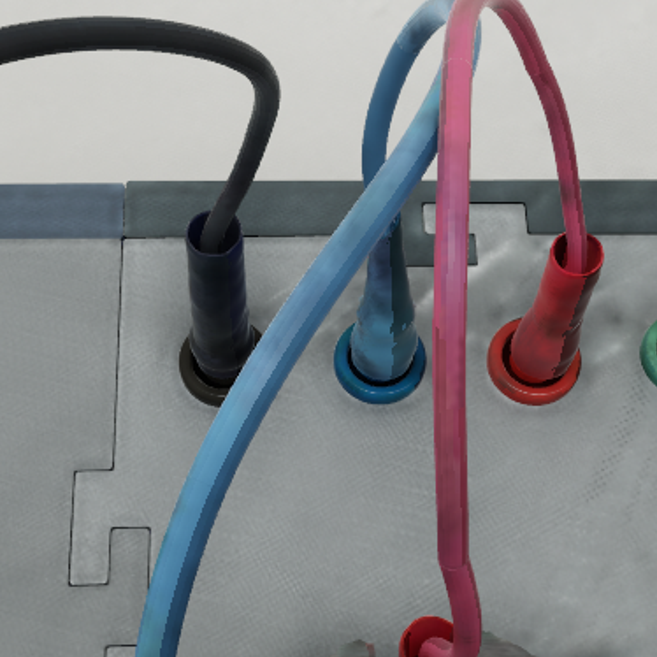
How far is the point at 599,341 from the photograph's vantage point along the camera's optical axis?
0.599 feet

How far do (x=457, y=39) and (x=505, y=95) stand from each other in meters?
0.222

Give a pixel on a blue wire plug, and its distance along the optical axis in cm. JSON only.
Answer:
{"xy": [387, 322], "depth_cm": 16.2}

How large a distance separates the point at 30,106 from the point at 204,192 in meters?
0.128

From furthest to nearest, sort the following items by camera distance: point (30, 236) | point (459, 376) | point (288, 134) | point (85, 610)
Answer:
point (288, 134), point (30, 236), point (85, 610), point (459, 376)

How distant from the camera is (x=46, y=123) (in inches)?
11.86

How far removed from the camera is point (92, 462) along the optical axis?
0.172m

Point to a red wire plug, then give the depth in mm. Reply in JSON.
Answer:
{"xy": [536, 346], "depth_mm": 169}

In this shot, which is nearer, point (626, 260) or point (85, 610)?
point (85, 610)

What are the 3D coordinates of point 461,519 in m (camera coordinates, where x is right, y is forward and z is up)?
(0.010, 0.089, -0.014)

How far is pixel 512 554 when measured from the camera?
168 millimetres

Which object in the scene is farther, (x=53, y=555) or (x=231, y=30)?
(x=231, y=30)

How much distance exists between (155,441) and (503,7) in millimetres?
86

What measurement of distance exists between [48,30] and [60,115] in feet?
0.698

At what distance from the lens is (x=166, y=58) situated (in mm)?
311

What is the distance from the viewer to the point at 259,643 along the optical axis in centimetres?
16.1

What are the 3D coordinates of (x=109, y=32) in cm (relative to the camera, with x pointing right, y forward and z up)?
(-1.8, 10.0, 2.4)

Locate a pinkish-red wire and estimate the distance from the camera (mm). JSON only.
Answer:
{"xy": [454, 211], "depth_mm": 86}

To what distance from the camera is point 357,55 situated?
1.029 feet

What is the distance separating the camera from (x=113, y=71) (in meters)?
0.309
